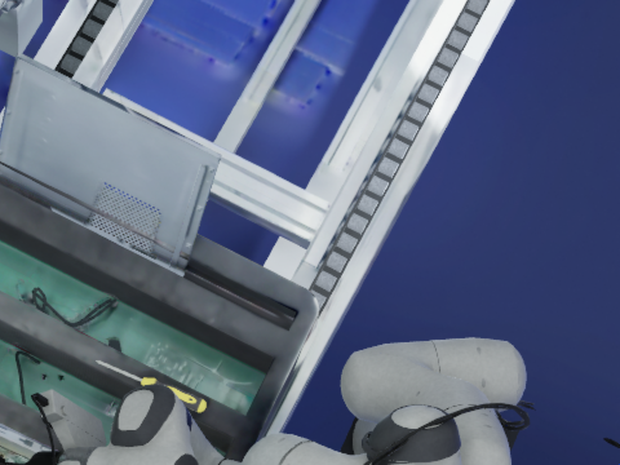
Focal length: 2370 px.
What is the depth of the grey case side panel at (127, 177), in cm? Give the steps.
Physical span: about 33.2 cm
Edges: (3, 115), (202, 215)
Apparent span = sqrt((202 - 3)^2 + (215 - 115)^2) = 223 px
Distance = focal length * physical span / apparent span = 2370 * 33.2 / 223 = 352.8 cm
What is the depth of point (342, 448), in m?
3.583
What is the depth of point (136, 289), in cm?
355.6
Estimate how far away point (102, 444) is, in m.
3.230
